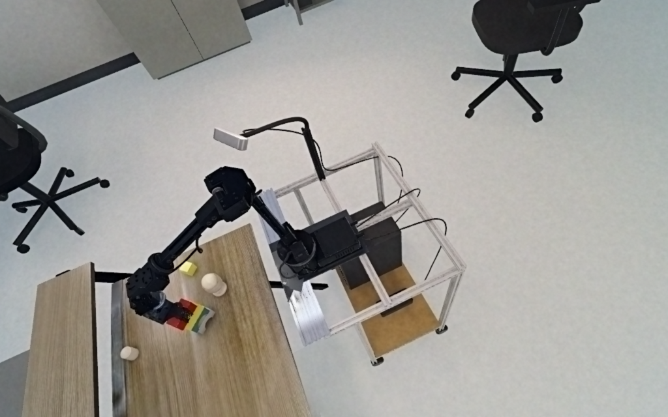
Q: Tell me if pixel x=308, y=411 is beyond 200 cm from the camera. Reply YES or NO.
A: NO
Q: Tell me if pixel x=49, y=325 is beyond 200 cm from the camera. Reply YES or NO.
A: NO
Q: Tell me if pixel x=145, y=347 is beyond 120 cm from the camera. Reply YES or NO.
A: NO
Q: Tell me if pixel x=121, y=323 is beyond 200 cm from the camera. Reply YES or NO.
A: NO
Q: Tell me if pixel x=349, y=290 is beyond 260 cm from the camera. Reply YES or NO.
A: NO
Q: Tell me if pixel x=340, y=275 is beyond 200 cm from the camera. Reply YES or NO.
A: NO
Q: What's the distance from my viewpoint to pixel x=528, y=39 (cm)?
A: 164.5 cm
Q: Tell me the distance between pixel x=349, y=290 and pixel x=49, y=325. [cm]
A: 97.9 cm
